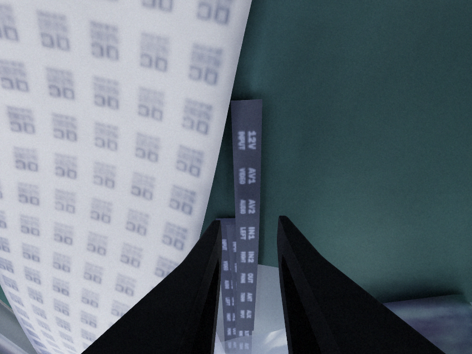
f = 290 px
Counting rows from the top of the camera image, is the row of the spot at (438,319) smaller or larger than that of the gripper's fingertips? Larger.
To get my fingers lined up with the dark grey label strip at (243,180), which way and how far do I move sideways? Left 0.1 inches.
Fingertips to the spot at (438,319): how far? About 5.3 inches.
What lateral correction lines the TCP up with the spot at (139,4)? Left 1.4 inches.
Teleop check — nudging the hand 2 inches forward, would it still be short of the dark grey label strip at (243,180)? No.
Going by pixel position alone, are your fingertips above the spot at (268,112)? No.
